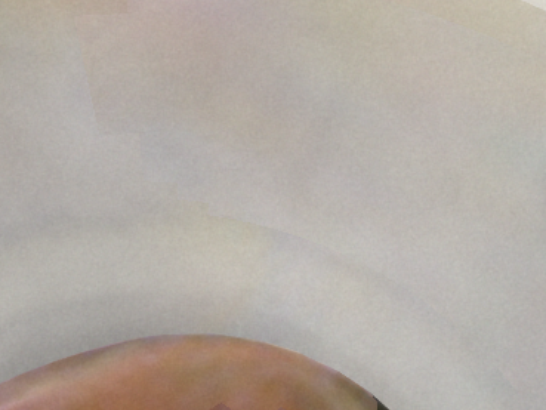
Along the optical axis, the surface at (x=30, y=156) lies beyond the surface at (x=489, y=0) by 0.9 in.
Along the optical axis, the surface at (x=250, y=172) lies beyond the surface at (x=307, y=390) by 1.3 in.
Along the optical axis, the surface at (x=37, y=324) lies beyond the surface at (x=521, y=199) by 1.0 in.
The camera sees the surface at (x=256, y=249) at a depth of 5.0 in.
